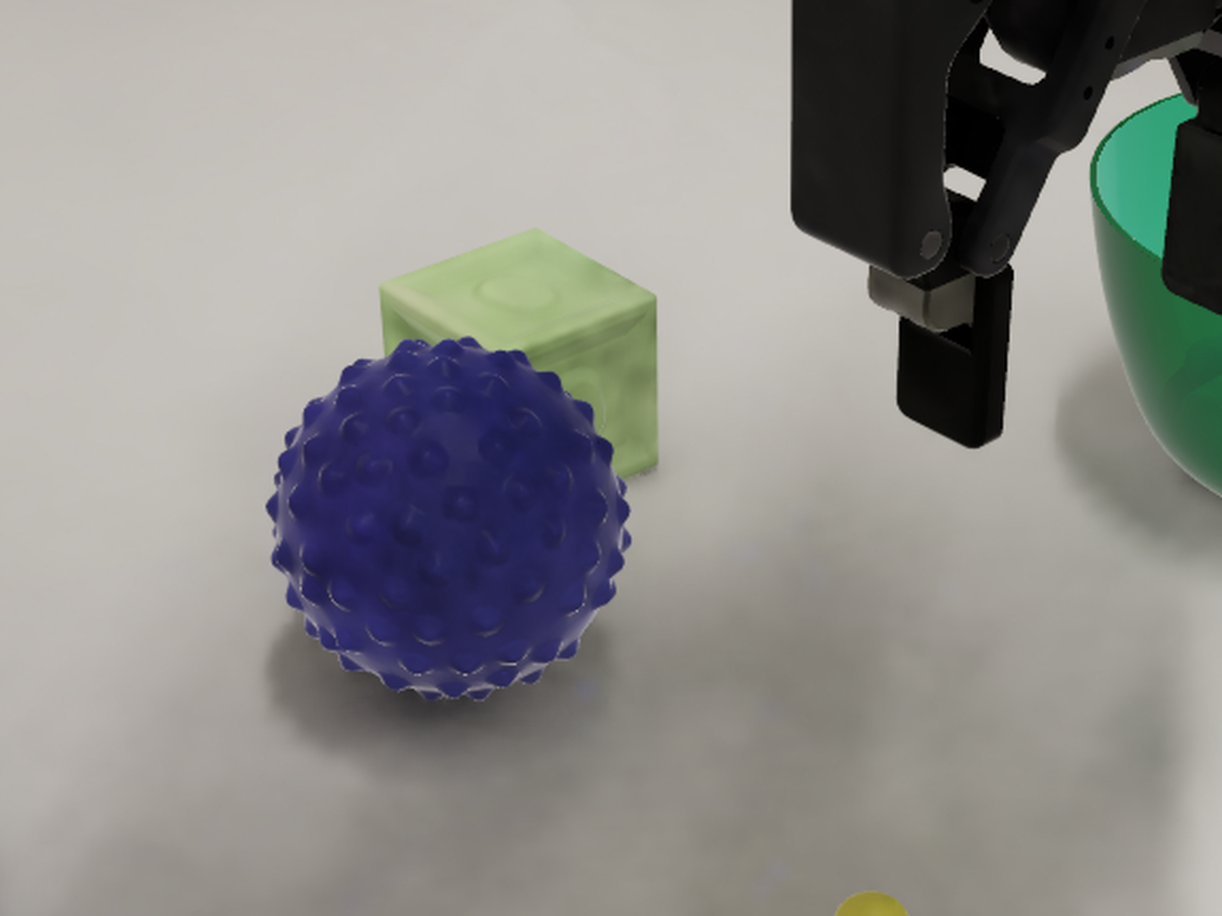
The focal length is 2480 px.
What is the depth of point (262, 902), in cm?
54.6
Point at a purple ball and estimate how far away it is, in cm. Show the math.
Location: (472, 585)
Edge pixels: (278, 467), (622, 568)
Span in the image = √((622 − 278)² + (568 − 467)²) = 359 px
True span ≈ 8.3 cm
Distance = focal length × true span / span in the image = 2480 × 8.3 / 359 = 57.3 cm
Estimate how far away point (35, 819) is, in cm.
56.7
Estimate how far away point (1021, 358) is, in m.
0.75
